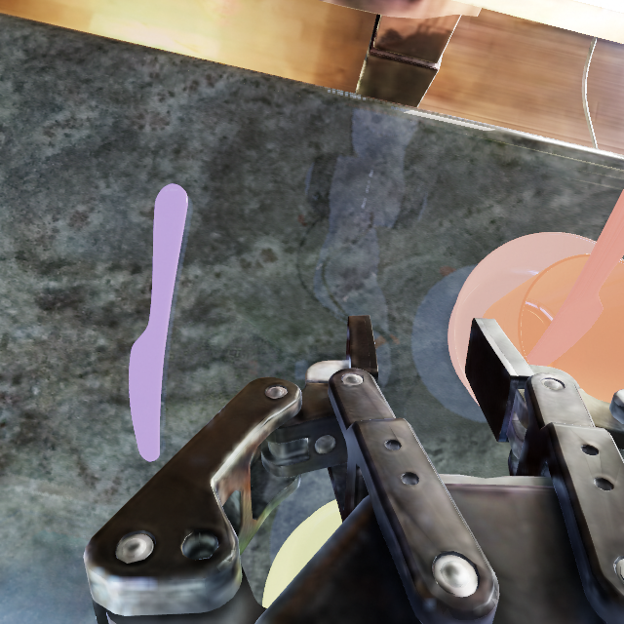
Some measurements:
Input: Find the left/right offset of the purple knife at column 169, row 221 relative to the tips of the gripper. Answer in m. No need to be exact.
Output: About 0.13 m to the left.
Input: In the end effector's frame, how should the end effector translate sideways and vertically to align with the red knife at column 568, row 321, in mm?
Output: You'd move 104 mm to the right and 42 mm down.
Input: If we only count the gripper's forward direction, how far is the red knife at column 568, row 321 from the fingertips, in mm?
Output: Close to 103 mm.
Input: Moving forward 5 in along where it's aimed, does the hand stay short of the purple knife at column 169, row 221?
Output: yes
